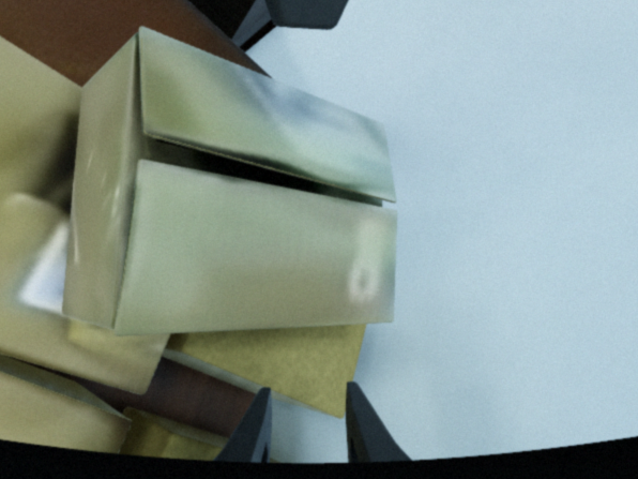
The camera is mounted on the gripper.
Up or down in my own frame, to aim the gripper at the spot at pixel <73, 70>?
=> up
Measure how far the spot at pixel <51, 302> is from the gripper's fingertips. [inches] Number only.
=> 3.8
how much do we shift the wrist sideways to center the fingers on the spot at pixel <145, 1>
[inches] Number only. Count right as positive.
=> -4.6
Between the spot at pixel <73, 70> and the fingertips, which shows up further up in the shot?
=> the spot at pixel <73, 70>
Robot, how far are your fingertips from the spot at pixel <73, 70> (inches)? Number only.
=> 9.4
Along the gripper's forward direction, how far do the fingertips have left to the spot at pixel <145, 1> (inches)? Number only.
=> 8.9
